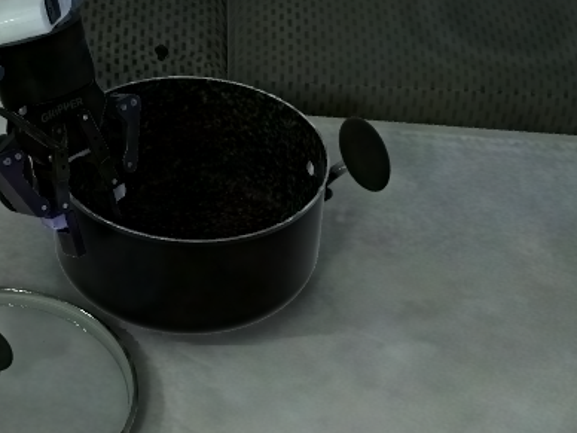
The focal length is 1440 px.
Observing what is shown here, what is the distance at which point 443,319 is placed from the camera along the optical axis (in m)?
1.200

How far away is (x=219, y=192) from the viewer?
1.302m

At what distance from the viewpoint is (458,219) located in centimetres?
130.7

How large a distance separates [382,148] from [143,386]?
0.919ft

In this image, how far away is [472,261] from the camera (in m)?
1.263

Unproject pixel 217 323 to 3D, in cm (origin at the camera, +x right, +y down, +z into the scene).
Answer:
(-5.6, 8.5, 113.4)

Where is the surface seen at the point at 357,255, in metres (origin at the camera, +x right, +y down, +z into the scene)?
(0.060, 0.034, 1.256)

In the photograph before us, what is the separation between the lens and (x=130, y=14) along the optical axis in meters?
1.560

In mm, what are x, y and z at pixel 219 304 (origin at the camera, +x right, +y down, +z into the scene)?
(-54, 69, 1121)

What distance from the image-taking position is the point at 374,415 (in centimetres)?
110.6

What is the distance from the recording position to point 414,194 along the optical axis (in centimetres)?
133.2

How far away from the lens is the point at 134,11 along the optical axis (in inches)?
61.62

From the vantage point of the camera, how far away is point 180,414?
1.089 meters
